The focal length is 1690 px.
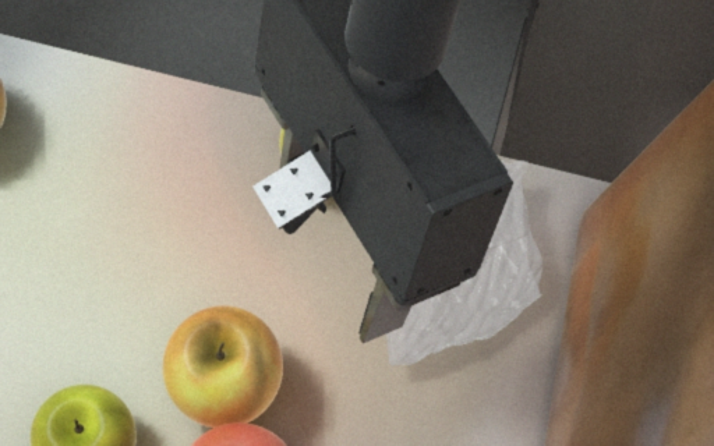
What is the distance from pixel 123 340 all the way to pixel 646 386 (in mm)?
367

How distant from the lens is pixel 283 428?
1088 mm

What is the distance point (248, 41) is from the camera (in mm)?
1721

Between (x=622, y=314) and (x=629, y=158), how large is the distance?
1.05 metres

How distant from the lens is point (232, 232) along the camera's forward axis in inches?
44.91

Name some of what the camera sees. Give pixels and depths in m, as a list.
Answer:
- yellow apple [215,368]: 1.036 m

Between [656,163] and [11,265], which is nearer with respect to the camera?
[656,163]

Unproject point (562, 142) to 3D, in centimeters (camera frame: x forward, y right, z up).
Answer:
(203.0, 24.7, 9.6)

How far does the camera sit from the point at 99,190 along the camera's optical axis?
1.15 meters

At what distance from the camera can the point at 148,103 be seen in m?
1.18

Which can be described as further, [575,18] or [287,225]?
[575,18]

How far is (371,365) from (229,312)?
112mm

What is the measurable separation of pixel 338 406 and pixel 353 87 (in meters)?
0.36

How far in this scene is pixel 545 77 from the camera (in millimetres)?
2063

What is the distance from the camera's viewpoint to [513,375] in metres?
1.10

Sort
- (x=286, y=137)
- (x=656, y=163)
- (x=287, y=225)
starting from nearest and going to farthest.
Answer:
(x=287, y=225) < (x=286, y=137) < (x=656, y=163)

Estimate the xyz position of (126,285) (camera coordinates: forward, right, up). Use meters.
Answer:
(1.126, -0.154, -0.041)

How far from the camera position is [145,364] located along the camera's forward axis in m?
1.10
